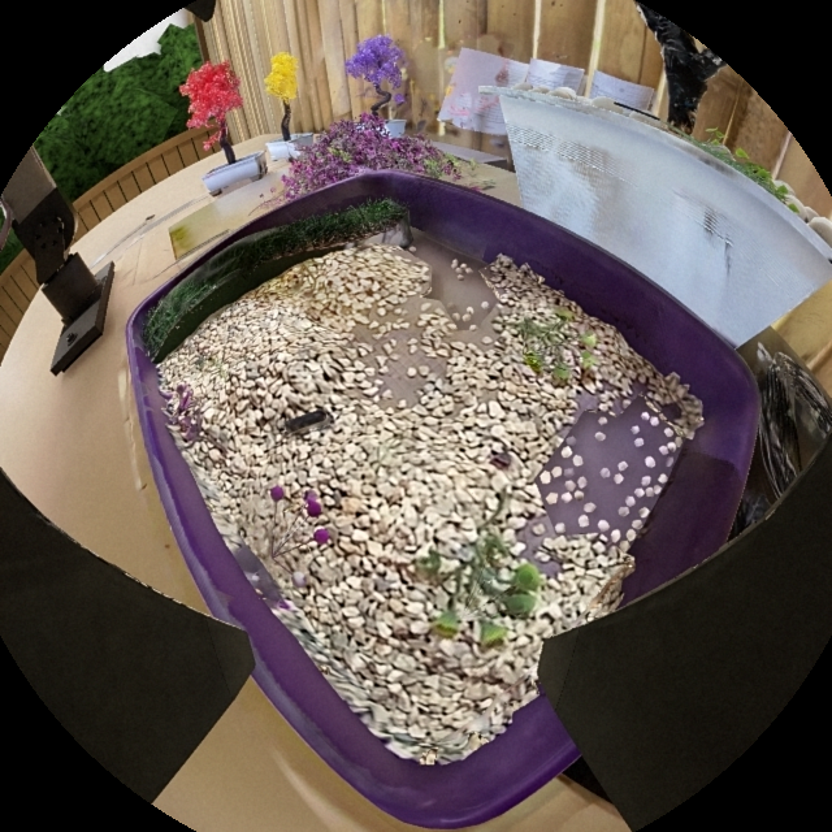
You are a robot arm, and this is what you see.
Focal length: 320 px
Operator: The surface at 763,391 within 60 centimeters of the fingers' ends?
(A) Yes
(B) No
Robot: A
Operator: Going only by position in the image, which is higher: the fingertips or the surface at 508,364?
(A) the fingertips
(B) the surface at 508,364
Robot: B
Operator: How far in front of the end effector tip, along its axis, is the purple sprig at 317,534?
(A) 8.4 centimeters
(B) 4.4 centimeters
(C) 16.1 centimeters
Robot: B
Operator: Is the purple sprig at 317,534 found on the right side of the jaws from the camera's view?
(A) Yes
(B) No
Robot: B
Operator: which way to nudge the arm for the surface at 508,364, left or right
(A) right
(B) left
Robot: A
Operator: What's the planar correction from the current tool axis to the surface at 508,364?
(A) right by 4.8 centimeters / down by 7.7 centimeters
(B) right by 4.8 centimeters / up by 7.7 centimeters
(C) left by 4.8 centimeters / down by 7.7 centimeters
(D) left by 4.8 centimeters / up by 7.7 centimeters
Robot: B
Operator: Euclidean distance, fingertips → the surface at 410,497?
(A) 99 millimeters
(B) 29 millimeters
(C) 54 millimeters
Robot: C
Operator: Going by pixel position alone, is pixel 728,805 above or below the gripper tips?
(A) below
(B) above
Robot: A
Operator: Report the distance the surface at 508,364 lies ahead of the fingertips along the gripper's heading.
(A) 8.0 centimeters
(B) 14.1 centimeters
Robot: A
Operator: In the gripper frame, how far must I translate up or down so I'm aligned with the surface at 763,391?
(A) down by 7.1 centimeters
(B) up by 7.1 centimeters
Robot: B
